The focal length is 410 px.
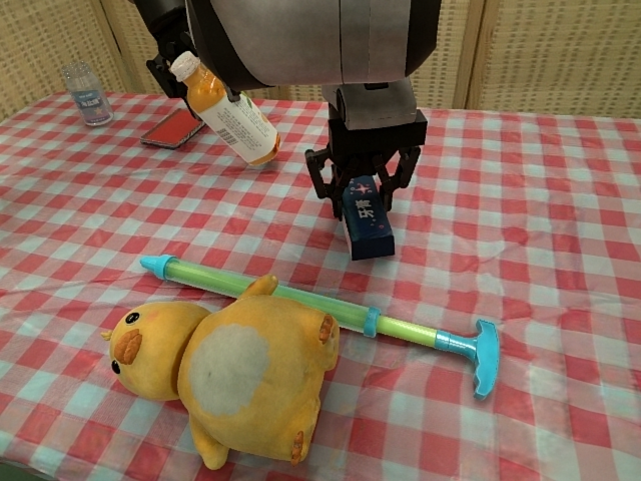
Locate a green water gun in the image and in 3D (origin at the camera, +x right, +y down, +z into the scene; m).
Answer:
[489, 356], at (0.159, 0.109, 0.382)

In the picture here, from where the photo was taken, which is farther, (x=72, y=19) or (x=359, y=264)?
(x=72, y=19)

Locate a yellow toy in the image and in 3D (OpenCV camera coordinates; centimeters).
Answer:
(256,409), at (-4.6, 12.3, 29.7)

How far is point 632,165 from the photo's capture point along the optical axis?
1.983 ft

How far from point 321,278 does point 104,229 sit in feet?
1.076

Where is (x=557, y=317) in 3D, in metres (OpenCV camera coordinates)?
(0.250, 0.081, 0.429)

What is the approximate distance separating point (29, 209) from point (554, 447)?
74.1 cm

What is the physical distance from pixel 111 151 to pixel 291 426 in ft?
2.095

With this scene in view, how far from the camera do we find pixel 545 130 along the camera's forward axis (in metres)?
0.686

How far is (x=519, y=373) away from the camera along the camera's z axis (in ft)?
1.271

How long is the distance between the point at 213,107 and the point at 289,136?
0.673 ft

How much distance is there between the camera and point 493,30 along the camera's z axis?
894 mm

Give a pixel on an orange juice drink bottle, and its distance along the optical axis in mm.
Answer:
[234, 129], 580 mm

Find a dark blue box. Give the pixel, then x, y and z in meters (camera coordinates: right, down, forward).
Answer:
[368,202], at (0.060, -0.048, 0.516)

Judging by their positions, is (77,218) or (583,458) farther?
(77,218)

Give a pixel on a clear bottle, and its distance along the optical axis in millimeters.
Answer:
(90, 87), 765 millimeters

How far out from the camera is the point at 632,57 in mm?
913

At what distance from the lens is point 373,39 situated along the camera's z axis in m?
0.266

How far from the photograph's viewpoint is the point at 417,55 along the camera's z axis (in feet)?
0.920

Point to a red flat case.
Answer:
(183,122)

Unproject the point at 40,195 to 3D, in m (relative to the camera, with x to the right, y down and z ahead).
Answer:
(-0.451, -0.072, 0.654)

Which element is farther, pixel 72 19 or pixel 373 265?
pixel 72 19

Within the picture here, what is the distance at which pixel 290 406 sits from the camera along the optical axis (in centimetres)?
30.6
